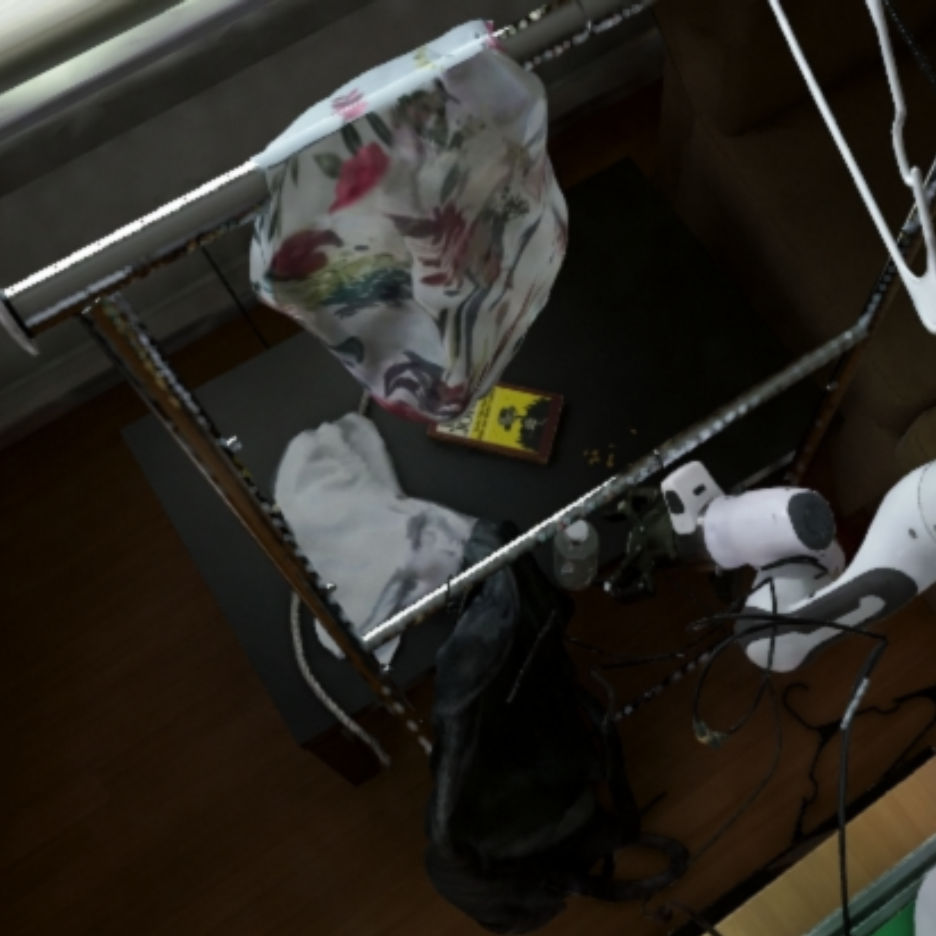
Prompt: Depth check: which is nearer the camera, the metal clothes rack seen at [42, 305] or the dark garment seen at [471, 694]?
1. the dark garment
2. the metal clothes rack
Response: 2

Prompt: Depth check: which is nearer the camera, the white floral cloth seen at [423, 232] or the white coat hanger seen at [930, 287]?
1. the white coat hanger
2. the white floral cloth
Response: 2

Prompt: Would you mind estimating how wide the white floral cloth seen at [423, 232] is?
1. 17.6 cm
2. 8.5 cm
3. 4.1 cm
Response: 1

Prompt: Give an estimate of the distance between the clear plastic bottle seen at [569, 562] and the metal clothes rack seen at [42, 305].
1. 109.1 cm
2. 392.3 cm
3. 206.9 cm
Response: 1

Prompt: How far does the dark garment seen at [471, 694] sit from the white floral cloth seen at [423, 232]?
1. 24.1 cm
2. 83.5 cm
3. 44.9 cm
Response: 2

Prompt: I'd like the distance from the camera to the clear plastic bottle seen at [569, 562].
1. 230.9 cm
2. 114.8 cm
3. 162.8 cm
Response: 3

